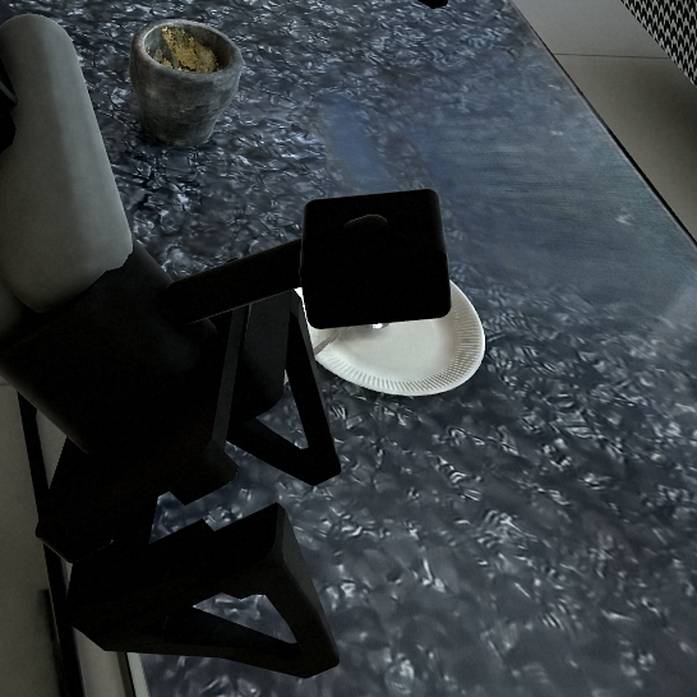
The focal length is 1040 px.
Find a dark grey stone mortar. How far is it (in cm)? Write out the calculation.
Pixel: (178, 95)
Endpoints: (185, 20), (185, 146)
Size in pixels = 146 - 20 = 126 px
Actual size ≈ 12.6 cm
Depth = focal length · actual size / size in pixels = 1040 · 12.6 / 126 = 104.0 cm
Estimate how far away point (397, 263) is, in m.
0.29
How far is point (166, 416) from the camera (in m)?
0.31
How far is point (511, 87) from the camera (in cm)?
132.1
